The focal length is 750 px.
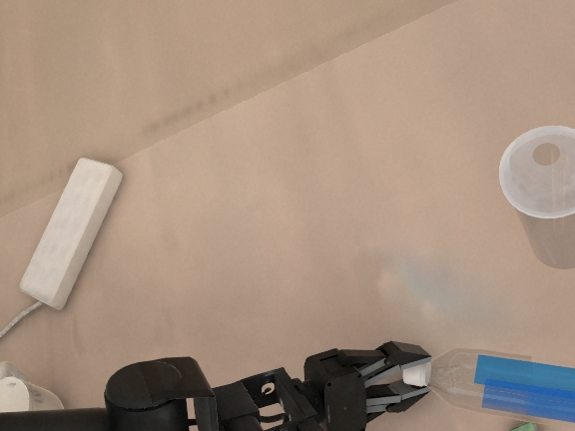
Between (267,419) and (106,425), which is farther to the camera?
(267,419)

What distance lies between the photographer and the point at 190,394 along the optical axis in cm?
70.3

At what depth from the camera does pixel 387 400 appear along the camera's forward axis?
819 millimetres

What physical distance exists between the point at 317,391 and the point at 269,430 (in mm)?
76

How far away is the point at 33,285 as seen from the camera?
1130mm

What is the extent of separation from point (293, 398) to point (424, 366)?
0.153 meters

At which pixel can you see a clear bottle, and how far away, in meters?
(541, 398), 0.754 meters

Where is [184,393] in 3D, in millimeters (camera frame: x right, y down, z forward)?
(-98, 169, 702)

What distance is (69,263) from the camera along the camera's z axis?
1.121 metres

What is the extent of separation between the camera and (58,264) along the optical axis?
1.129m

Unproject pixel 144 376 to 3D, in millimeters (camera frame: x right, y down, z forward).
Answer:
(-140, 158, 724)

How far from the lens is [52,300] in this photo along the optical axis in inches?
43.49

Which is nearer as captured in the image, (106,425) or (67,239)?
(106,425)

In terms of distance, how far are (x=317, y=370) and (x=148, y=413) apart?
189 millimetres

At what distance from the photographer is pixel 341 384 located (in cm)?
77.2

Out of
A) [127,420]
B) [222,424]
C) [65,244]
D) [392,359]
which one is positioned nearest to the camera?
[127,420]

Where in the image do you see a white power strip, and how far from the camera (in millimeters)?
(57, 275), 1121 millimeters

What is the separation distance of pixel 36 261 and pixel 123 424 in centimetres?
52.4

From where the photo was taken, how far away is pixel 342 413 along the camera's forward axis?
784 mm
